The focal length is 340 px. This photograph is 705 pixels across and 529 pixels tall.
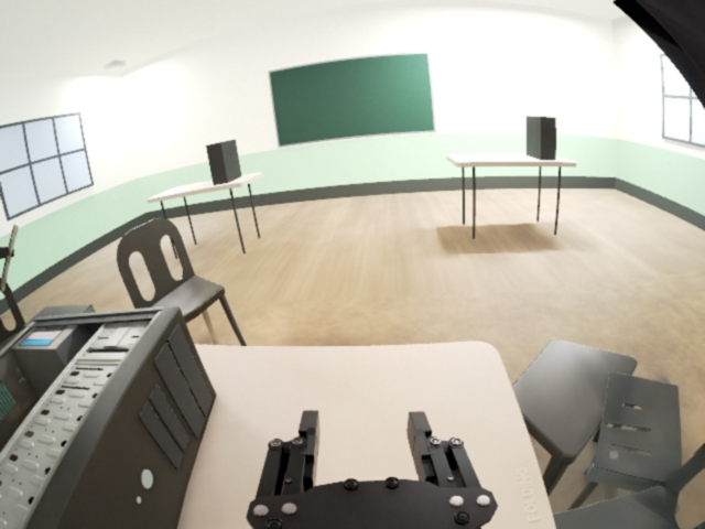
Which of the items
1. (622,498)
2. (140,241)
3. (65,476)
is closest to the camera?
(65,476)

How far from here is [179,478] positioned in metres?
0.32

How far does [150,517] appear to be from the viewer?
24.0 centimetres

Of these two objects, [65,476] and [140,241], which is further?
[140,241]

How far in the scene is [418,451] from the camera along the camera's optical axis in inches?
5.48

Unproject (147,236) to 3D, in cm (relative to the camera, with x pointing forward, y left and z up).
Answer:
(147.6, 102.3, 14.0)

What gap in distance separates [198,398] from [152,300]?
4.256 ft

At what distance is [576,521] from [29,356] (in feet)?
3.38

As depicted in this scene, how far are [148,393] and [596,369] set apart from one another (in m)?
1.10

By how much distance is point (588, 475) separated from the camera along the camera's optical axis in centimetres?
53.6

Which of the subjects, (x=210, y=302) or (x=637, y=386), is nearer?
(x=637, y=386)

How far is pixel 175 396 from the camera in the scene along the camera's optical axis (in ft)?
1.21

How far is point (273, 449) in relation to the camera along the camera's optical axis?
13.2cm

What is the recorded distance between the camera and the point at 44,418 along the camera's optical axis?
237 millimetres

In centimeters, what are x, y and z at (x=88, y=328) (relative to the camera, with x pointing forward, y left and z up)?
(44.1, 44.1, -10.8)

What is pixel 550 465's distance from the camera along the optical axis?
0.64 meters

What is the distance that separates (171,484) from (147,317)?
8.97 inches
